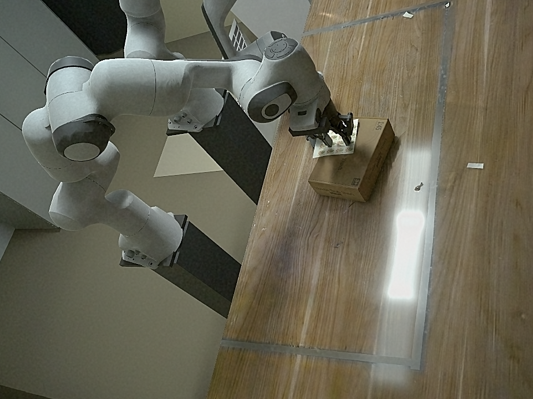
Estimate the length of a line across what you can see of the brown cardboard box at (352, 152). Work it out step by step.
Real span ≈ 22.1 cm
Opposite edges: (335, 196), (368, 116)
Span in the image = √((368 − 335)² + (196 − 116)²) = 87 px
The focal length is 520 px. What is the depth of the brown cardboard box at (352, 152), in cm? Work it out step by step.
Distance from the camera = focal length × real span ÷ span in the image = 520 × 22.1 ÷ 87 = 132.1 cm
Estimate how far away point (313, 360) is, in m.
1.171
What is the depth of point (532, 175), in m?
1.123
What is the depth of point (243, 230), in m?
2.624
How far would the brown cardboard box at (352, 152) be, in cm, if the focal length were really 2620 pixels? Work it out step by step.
Distance from the camera = focal length × real span ÷ span in the image = 2620 × 22.1 ÷ 87 = 665.5 cm
